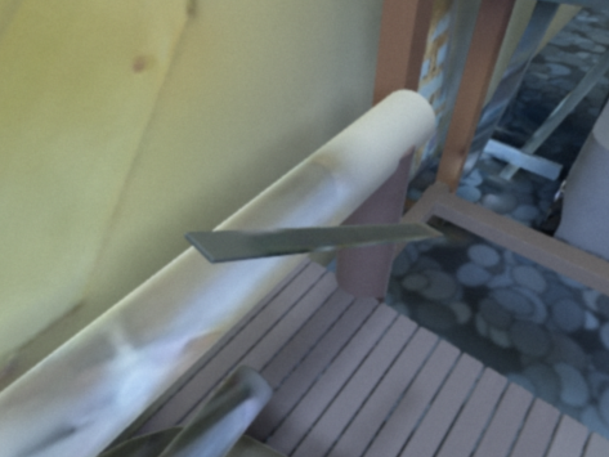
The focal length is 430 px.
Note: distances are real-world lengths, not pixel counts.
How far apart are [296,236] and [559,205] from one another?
3.047ft

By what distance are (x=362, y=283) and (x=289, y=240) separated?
0.356 metres

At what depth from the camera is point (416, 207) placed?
0.969 m

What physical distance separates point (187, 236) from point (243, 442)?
0.311 meters

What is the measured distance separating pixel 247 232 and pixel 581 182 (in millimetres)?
901

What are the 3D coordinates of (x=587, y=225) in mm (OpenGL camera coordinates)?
(584, 5, -894)

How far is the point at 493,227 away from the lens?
0.926 metres

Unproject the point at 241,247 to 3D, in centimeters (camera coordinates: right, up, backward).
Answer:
(-2.5, -0.8, -17.1)

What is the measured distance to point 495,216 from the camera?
3.109 feet

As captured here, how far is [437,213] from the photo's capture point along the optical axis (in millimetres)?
1003

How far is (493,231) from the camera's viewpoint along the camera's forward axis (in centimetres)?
93.0

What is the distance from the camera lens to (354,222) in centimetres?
46.8

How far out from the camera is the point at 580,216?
2.942 feet

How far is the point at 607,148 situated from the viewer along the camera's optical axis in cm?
80.0

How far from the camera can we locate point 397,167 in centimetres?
41.1

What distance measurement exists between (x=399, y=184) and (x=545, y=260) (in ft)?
2.028

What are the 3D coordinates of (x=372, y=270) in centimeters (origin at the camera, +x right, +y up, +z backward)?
(8.2, -5.1, -51.9)
